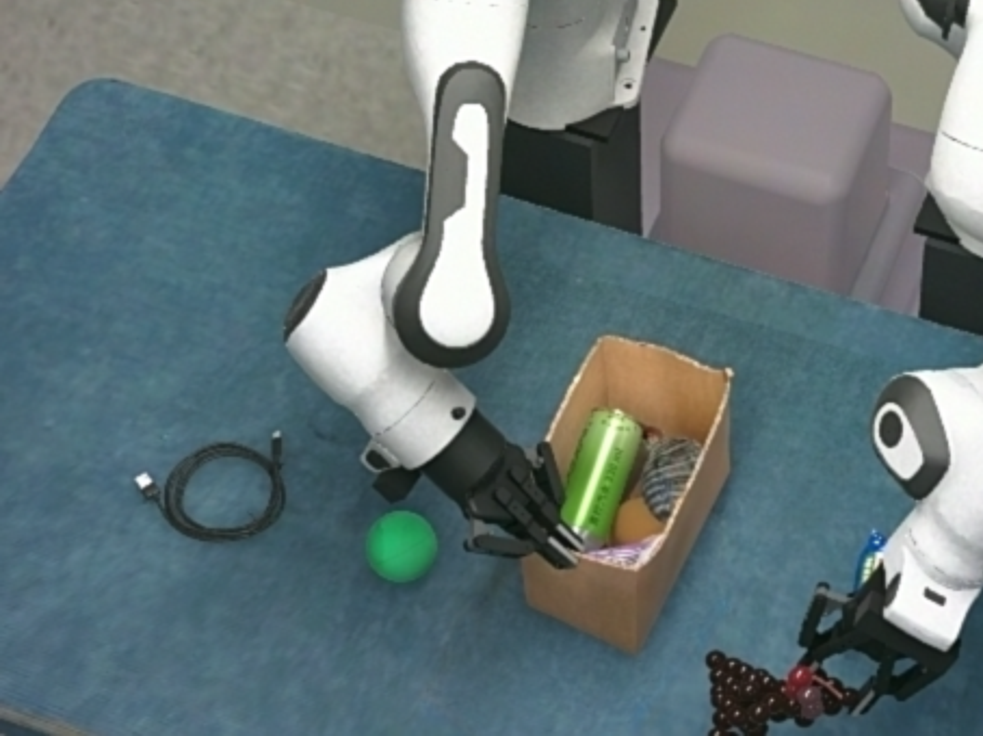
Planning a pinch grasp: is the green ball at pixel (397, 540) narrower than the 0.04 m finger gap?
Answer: No.
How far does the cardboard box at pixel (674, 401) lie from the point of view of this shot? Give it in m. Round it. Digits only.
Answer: 3.7
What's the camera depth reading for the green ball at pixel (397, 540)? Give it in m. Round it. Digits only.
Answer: 3.6
